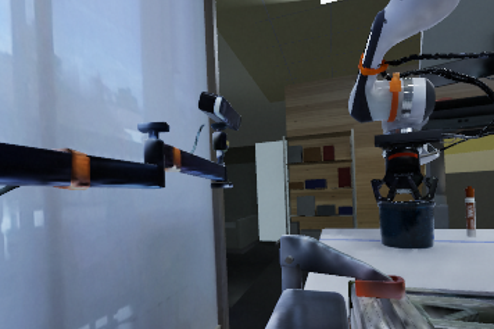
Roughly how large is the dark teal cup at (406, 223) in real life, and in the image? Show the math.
Real span ≈ 9.3 cm
Endpoints: (406, 201), (406, 248)
Span in pixels = 248 - 201 = 47 px
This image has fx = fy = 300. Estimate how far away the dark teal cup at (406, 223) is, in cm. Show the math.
Depth = focal length · real span / span in pixels = 300 · 9.3 / 47 = 59.4 cm
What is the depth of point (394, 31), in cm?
60.1
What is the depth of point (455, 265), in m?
0.465
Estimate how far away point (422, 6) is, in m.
0.547
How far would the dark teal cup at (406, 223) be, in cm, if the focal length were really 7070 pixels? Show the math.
Depth = focal length · real span / span in pixels = 7070 · 9.3 / 47 = 1399.0 cm
